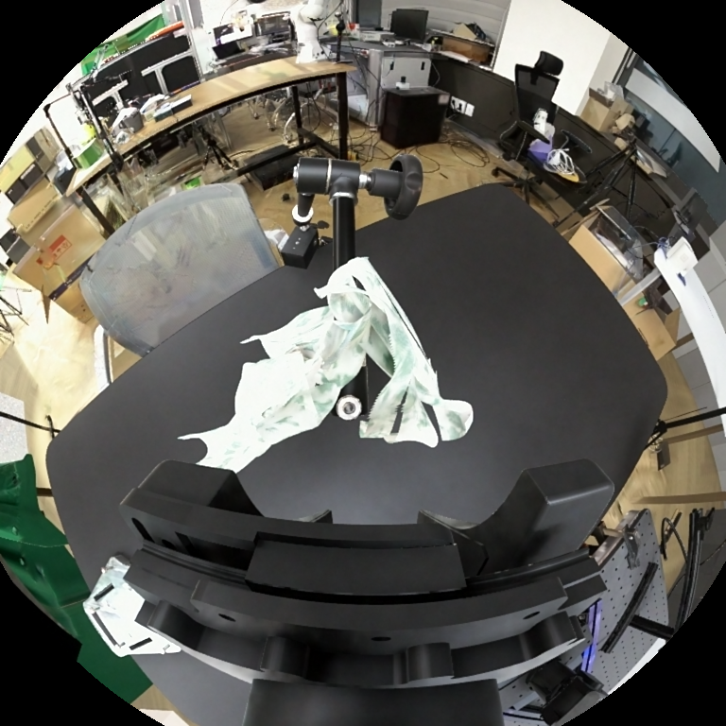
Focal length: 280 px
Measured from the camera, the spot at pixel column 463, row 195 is 0.55 m away.
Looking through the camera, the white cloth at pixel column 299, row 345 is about 0.22 m away.
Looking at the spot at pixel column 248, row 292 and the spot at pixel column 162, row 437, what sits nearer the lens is the spot at pixel column 162, row 437.
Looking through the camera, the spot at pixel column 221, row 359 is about 0.40 m away.
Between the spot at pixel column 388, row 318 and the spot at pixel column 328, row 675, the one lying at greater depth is the spot at pixel column 388, row 318.
